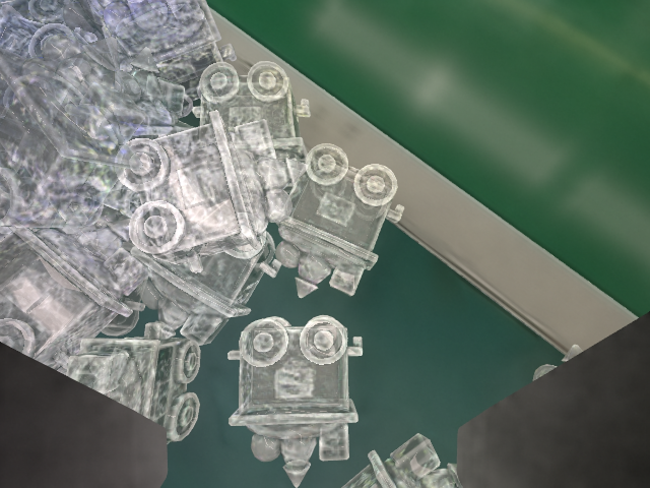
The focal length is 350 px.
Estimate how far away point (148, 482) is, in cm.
7.3
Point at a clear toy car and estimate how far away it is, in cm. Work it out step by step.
Pixel: (283, 410)
Edge pixels: (238, 402), (352, 400)
Apparent size = √((352 − 238)² + (402 − 400)²) = 114 px
Actual size ≈ 5.0 cm
Distance = focal length × actual size ÷ apparent size = 350 × 5.0 ÷ 114 = 15.4 cm
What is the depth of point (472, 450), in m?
0.073
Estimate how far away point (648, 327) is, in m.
0.035
